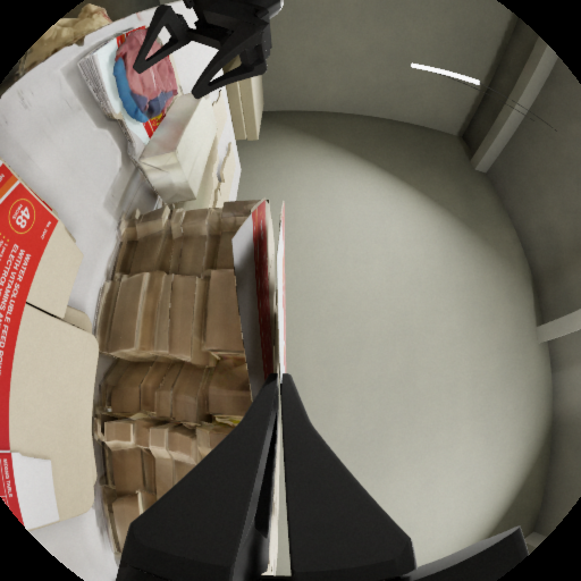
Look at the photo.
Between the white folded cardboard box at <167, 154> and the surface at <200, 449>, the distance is 43.0 centimetres.
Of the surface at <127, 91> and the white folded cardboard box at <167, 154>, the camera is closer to the surface at <127, 91>.
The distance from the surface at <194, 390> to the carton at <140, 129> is 42.1 centimetres.
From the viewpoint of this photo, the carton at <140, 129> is 29.8 centimetres away.
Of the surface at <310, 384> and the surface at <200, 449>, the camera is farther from the surface at <310, 384>.
